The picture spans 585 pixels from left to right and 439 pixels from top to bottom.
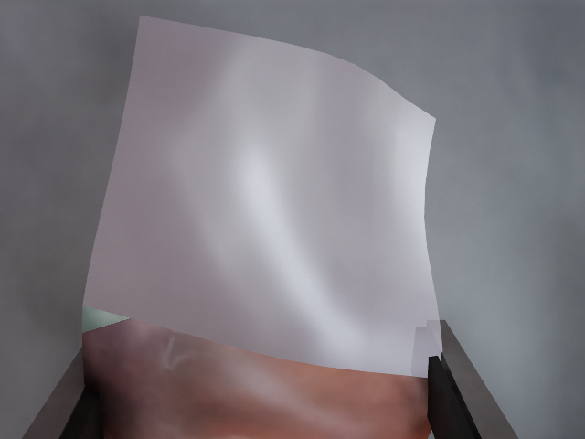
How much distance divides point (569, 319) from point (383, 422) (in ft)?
0.258

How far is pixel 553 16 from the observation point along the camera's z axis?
0.508 ft

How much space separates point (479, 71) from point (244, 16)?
0.231 feet

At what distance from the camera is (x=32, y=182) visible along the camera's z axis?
0.492ft

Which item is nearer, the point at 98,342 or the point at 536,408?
the point at 98,342

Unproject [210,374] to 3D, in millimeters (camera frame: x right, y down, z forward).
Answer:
(-15, 28, 94)

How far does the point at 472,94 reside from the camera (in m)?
0.153

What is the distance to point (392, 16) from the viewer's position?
0.505 ft

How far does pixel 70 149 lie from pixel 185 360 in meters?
0.086

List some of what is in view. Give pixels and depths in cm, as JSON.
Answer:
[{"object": "sauce sachet", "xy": [252, 202], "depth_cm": 9.2}]

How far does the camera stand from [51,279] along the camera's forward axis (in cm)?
14.9

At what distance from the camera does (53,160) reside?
15.0 cm

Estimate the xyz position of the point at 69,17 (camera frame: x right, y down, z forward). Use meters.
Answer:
(-0.065, -0.059, 0.152)

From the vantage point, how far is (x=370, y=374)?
0.341ft

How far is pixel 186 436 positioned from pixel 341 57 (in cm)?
11.0

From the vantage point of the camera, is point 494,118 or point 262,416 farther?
point 494,118

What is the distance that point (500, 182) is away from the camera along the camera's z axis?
0.153m
